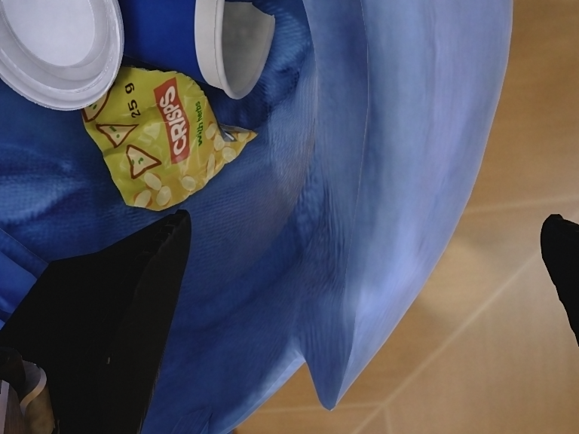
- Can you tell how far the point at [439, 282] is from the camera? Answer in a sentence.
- Seen from the camera, the point at [439, 282] lies at a depth of 43.0 cm.
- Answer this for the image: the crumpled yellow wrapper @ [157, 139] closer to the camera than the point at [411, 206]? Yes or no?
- no
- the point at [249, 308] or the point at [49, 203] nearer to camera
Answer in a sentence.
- Looking at the point at [249, 308] and the point at [49, 203], what sits nearer the lens is the point at [249, 308].
